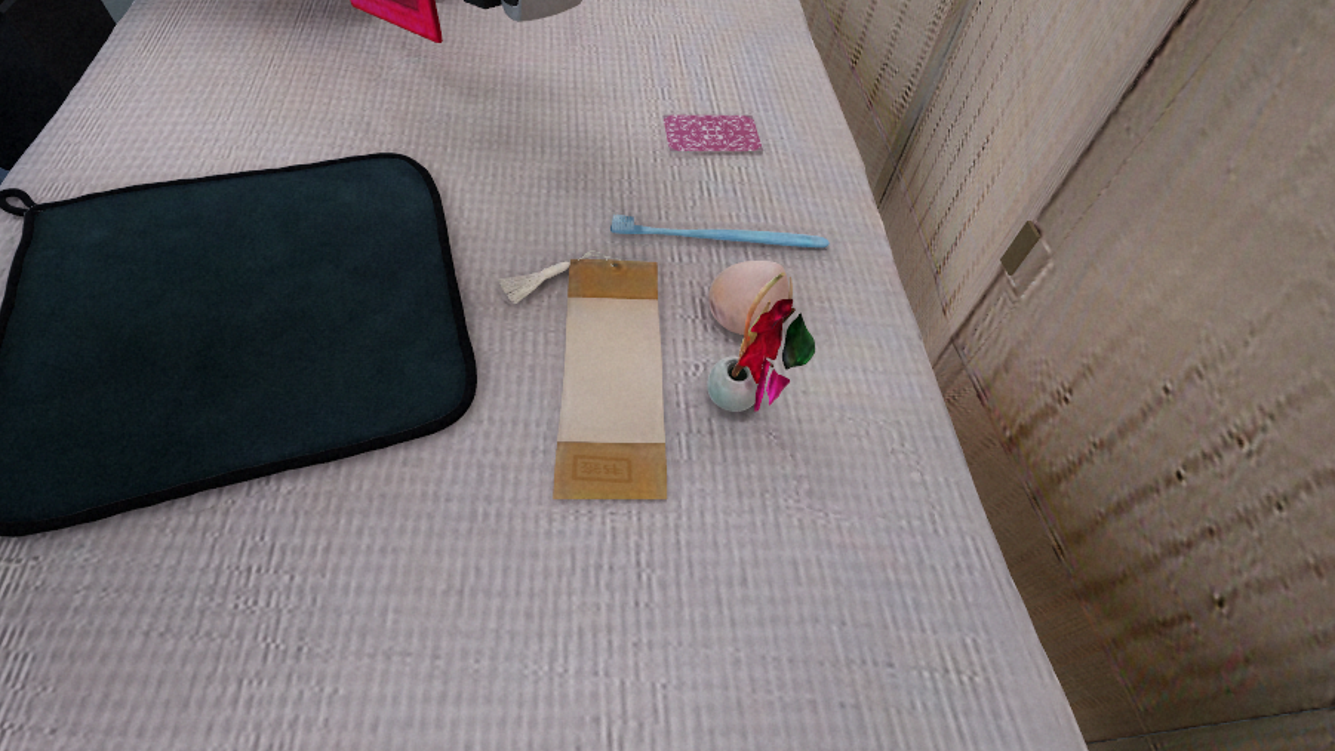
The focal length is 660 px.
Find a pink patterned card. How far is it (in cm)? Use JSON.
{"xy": [677, 141], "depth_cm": 65.3}
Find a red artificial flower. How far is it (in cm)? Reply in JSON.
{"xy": [756, 341], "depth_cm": 42.5}
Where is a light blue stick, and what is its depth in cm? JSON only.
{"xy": [620, 225], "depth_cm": 56.9}
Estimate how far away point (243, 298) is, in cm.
48.9
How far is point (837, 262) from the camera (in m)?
0.58
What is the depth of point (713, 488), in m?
0.45
